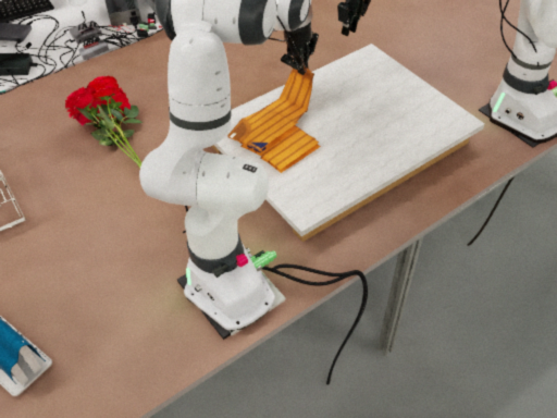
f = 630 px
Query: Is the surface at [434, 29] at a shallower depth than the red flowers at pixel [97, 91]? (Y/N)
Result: N
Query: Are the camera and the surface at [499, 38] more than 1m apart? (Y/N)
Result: Y
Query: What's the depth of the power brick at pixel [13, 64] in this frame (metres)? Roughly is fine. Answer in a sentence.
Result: The power brick at pixel [13, 64] appears at a camera distance of 2.0m.
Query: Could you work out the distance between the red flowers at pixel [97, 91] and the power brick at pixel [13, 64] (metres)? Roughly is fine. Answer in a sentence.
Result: A straight line from the red flowers at pixel [97, 91] to the power brick at pixel [13, 64] would be 0.5m long.
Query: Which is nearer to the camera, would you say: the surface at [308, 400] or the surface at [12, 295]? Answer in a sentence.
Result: Measured from the camera, the closer of the surface at [308, 400] and the surface at [12, 295] is the surface at [12, 295].
